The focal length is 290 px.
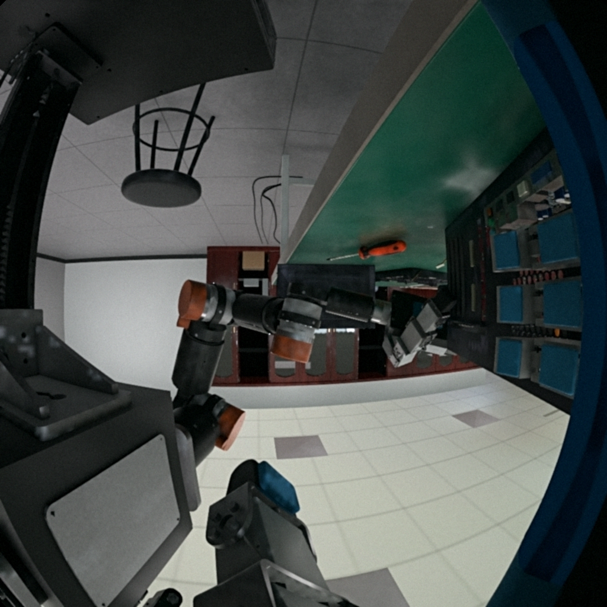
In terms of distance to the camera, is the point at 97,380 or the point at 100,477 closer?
the point at 100,477

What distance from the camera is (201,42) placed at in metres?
0.389

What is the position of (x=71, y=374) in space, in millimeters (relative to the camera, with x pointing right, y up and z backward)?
(-335, -102, -321)

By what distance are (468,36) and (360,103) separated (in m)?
0.120

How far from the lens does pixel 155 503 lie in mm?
311

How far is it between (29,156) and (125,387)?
18.42 inches

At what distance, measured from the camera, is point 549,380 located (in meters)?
0.113

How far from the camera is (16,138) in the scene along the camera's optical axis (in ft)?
0.915

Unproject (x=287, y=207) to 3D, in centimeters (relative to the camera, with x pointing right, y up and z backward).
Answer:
(-8.9, 52.8, -154.6)

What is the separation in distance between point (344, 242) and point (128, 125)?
4.320 feet

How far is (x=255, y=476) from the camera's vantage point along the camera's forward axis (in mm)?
96

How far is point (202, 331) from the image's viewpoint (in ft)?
2.071

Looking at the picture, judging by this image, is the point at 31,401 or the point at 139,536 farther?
the point at 139,536

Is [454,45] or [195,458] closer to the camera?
[454,45]

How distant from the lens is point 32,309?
329 mm

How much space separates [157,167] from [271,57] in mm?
1441

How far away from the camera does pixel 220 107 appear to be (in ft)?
3.484

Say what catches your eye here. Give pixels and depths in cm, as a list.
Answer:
- stool (166, 192): 92.8 cm
